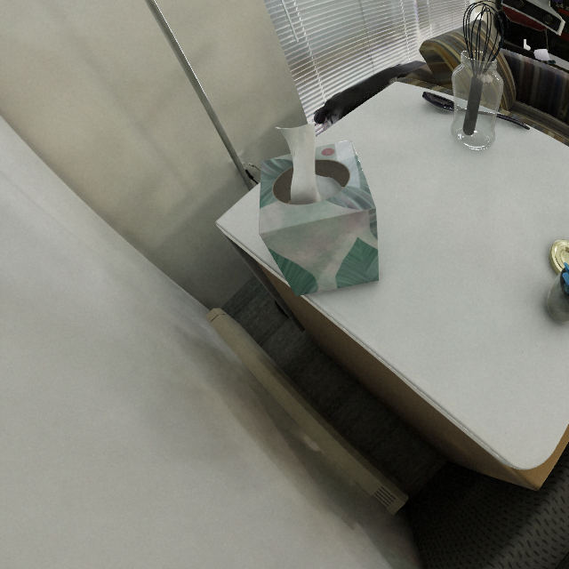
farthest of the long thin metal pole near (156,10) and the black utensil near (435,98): the black utensil
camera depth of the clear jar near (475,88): 294 millimeters
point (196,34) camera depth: 534 millimeters
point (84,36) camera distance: 362 millimeters
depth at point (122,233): 755 millimeters
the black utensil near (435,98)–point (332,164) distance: 411 millimeters
